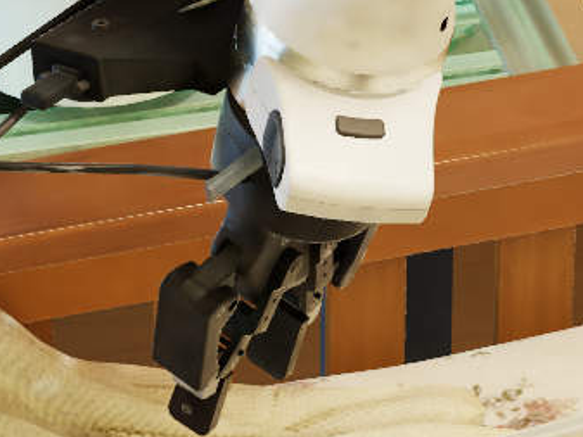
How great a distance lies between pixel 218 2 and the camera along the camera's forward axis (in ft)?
8.00

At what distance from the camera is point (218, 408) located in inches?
98.29

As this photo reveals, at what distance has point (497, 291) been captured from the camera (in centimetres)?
286.2

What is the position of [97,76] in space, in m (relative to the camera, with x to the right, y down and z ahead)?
(-0.081, -0.059, 2.390)

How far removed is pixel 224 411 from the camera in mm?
2749

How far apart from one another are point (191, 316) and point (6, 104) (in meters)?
0.48

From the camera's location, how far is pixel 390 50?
235.1cm

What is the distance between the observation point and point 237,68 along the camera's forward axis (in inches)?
94.09

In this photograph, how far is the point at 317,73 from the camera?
2357mm

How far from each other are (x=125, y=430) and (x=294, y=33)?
1.390 feet

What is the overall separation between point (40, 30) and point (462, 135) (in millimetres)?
401

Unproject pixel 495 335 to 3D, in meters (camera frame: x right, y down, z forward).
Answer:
(0.102, 0.059, 2.879)

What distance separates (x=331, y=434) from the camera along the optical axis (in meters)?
2.73

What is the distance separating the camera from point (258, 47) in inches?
93.39

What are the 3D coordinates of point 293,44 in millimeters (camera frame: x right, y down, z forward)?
(1, -72, 2354)
